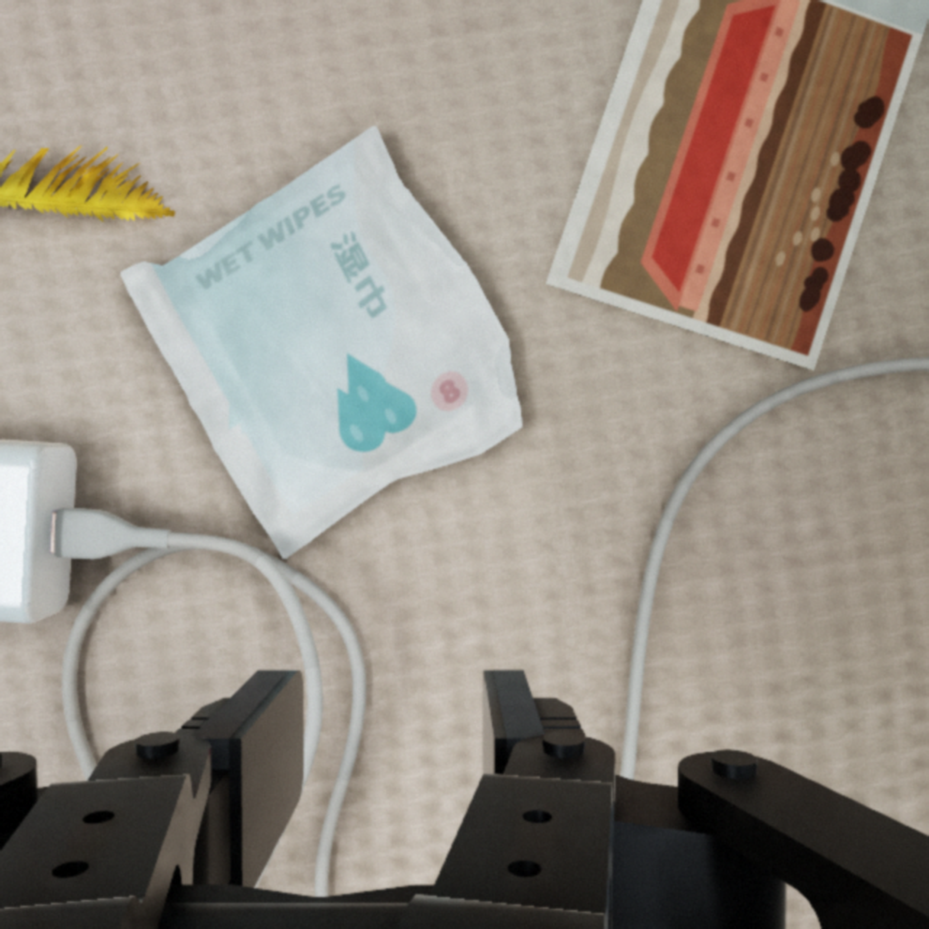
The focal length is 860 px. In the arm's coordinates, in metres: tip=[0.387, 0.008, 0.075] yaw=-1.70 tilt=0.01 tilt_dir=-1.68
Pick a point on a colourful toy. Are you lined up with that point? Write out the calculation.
Colourful toy: at (19, 183)
Going straight down, the gripper lands at: (419, 599)
Offset right in the picture: about -0.118 m
Offset up in the picture: about 0.126 m
Picture right, in the arm's axes = (cos(yaw), sin(yaw)) = (cos(-1.70), sin(-1.70)) = (-0.129, -0.992)
Picture up, in the arm's axes = (-sin(yaw), cos(yaw)) = (0.992, -0.129)
Move = offset right * picture right + offset up * picture up = -0.118 * (-0.129, -0.992) + 0.126 * (0.992, -0.129) = (0.140, 0.101) m
Goal = tip + move = (0.387, 0.008) + (0.140, 0.101) = (0.527, 0.109) m
Distance to move = sqrt(0.140^2 + 0.101^2) = 0.173 m
Lined up (within 0.02 m)? 0.173 >= 0.02, so no
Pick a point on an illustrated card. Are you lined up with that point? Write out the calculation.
Illustrated card: at (696, 187)
Going straight down, the gripper lands at: (419, 599)
Offset right in the picture: about 0.085 m
Offset up in the picture: about 0.127 m
Picture right, in the arm's axes = (cos(yaw), sin(yaw)) = (cos(-1.70), sin(-1.70)) = (-0.129, -0.992)
Picture up, in the arm's axes = (-sin(yaw), cos(yaw)) = (0.992, -0.129)
Move = offset right * picture right + offset up * picture up = 0.085 * (-0.129, -0.992) + 0.127 * (0.992, -0.129) = (0.115, -0.101) m
Goal = tip + move = (0.387, 0.008) + (0.115, -0.101) = (0.502, -0.093) m
Distance to move = sqrt(0.115^2 + (-0.101)^2) = 0.153 m
Lined up (within 0.02 m)? 0.153 >= 0.02, so no
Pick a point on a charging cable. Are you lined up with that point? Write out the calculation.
Charging cable: at (276, 572)
Going straight down, the gripper lands at: (419, 599)
Offset right in the picture: about -0.038 m
Offset up in the picture: about 0.012 m
Picture right, in the arm's axes = (cos(yaw), sin(yaw)) = (cos(-1.70), sin(-1.70)) = (-0.129, -0.992)
Picture up, in the arm's axes = (-sin(yaw), cos(yaw)) = (0.992, -0.129)
Move = offset right * picture right + offset up * picture up = -0.038 * (-0.129, -0.992) + 0.012 * (0.992, -0.129) = (0.017, 0.036) m
Goal = tip + move = (0.387, 0.008) + (0.017, 0.036) = (0.404, 0.044) m
Distance to move = sqrt(0.017^2 + 0.036^2) = 0.040 m
Lined up (within 0.02 m)? 0.040 >= 0.02, so no
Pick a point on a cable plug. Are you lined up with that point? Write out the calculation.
Cable plug: at (89, 536)
Going straight down, the gripper lands at: (419, 599)
Offset right in the picture: about -0.094 m
Offset up in the picture: about 0.022 m
Picture right, in the arm's axes = (cos(yaw), sin(yaw)) = (cos(-1.70), sin(-1.70)) = (-0.129, -0.992)
Picture up, in the arm's axes = (-sin(yaw), cos(yaw)) = (0.992, -0.129)
Move = offset right * picture right + offset up * picture up = -0.094 * (-0.129, -0.992) + 0.022 * (0.992, -0.129) = (0.034, 0.090) m
Goal = tip + move = (0.387, 0.008) + (0.034, 0.090) = (0.421, 0.098) m
Distance to move = sqrt(0.034^2 + 0.090^2) = 0.096 m
Lined up (within 0.02 m)? 0.096 >= 0.02, so no
